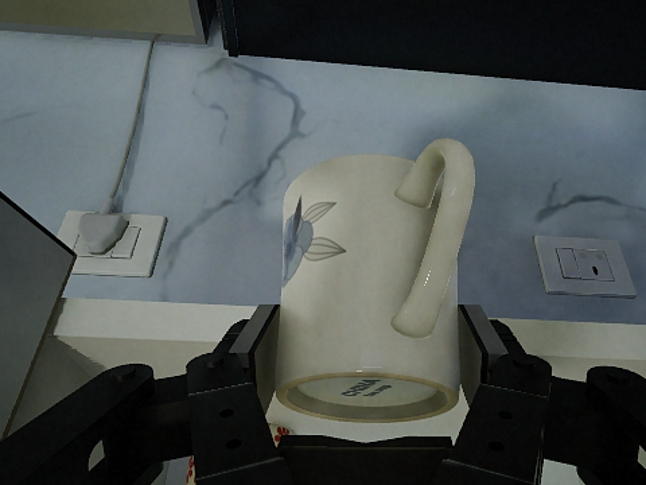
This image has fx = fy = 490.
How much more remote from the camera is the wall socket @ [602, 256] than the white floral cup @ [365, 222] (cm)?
48.4
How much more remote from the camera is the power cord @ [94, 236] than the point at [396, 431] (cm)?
17.1
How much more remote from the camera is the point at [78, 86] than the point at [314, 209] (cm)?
62.6
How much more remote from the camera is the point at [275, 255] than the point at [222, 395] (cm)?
52.5
